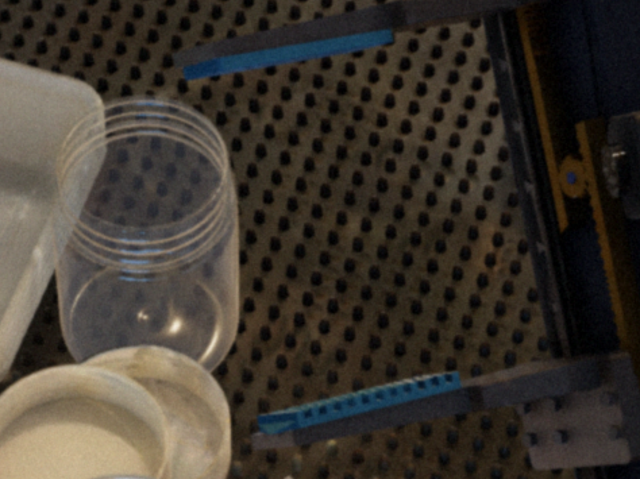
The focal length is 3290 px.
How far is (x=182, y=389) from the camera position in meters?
1.100

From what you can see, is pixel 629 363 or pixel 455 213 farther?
pixel 455 213

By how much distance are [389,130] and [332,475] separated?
0.148 metres

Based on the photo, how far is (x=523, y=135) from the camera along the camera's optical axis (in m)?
0.792

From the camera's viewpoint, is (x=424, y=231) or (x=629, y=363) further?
(x=424, y=231)

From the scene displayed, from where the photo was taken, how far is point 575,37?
0.778 meters

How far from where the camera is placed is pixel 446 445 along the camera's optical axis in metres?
1.124

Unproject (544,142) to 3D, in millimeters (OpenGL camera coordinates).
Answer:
(54, 23, -783)

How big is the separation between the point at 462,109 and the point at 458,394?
462mm

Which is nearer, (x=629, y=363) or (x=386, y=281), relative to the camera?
(x=629, y=363)

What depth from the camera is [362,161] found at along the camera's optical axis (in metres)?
1.190

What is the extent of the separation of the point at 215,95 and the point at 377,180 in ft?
0.231

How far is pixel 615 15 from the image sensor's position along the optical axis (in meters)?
0.774

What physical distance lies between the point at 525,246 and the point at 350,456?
0.106 m

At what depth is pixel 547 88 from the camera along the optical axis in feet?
2.568

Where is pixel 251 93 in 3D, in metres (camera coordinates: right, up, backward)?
(-0.025, 0.054, -1.210)

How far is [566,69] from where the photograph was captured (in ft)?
2.568

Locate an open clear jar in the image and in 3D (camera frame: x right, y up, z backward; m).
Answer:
[181, 251], at (-0.045, -0.004, -1.065)
